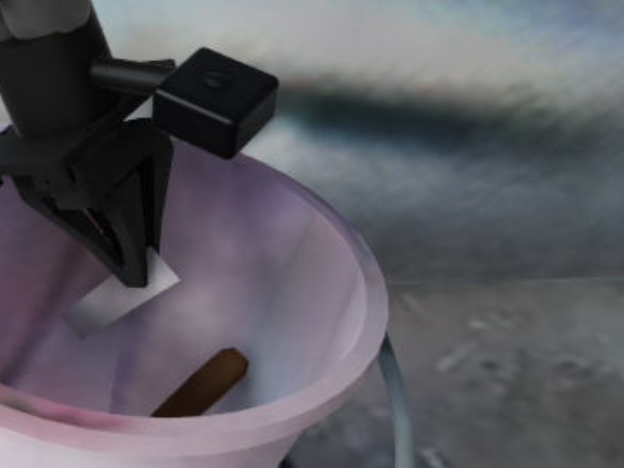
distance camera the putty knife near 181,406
61.0 cm
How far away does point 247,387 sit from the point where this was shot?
63.0 cm
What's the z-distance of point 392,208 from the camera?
83.0 cm
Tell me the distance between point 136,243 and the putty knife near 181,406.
12.3 cm
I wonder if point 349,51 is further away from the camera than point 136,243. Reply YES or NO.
YES
